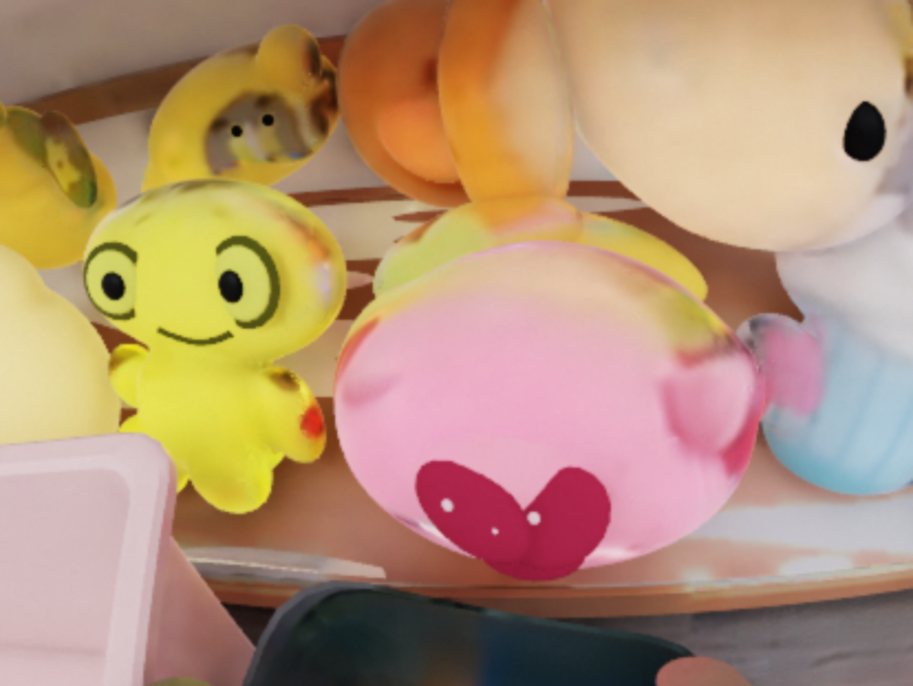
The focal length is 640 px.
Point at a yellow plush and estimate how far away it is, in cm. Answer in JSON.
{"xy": [263, 259], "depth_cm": 26.6}
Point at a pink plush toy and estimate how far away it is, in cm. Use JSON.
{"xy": [611, 360], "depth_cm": 20.7}
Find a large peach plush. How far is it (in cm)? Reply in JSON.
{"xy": [755, 126], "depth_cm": 21.7}
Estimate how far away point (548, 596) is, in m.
0.285
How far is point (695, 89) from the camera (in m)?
0.223
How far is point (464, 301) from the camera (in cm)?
23.4
